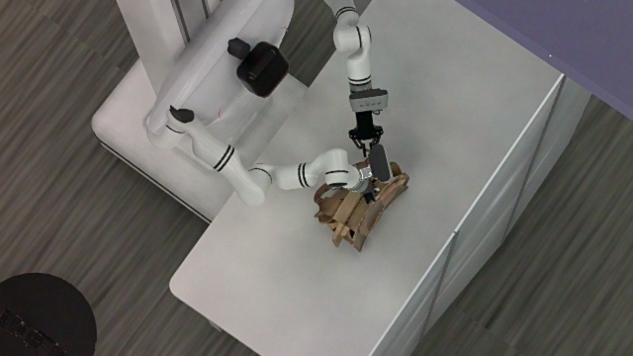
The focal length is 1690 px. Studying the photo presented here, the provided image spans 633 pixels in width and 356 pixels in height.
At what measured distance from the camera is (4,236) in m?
5.357

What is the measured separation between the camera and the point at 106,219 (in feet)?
17.592

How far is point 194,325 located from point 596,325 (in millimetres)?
1254

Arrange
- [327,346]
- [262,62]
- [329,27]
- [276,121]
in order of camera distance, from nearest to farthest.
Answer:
[262,62]
[327,346]
[276,121]
[329,27]

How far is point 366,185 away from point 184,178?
3.186 feet

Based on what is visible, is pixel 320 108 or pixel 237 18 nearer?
pixel 237 18

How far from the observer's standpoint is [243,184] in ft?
13.473

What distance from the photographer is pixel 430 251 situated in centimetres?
456.3

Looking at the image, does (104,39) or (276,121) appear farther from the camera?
(104,39)

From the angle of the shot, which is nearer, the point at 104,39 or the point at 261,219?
the point at 261,219

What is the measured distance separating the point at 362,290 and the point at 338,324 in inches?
4.47

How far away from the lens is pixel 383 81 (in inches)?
184.03

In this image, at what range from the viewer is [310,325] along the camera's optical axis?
4.525 metres

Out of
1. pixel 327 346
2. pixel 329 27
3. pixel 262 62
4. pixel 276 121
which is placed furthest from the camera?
pixel 329 27

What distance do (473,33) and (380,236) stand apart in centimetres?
63.4

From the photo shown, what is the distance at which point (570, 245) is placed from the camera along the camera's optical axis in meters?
5.308

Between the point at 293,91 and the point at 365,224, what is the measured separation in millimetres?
814

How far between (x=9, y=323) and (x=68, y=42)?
1.909 metres

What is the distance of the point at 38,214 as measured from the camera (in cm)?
537.1

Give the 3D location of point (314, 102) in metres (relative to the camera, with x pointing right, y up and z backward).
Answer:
(-0.007, 0.209, -4.665)

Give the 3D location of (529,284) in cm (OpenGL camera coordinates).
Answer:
(66.7, -33.3, -528.3)

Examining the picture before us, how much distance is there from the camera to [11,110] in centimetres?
545.1

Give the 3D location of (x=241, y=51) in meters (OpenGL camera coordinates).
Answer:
(-0.181, 0.306, -4.097)
